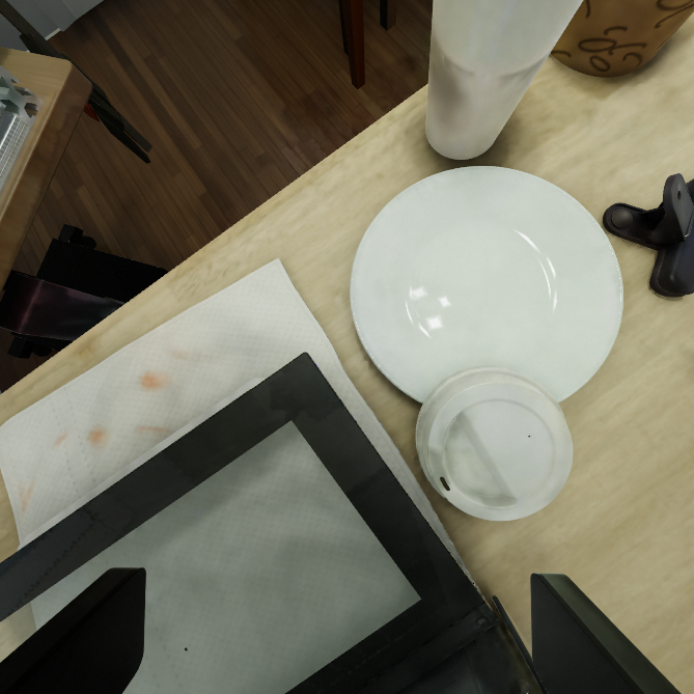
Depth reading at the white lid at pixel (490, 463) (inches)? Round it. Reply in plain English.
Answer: Its depth is about 6 in.
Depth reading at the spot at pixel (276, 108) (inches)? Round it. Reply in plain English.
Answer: Its depth is about 52 in.
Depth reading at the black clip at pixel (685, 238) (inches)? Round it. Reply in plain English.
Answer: Its depth is about 6 in.
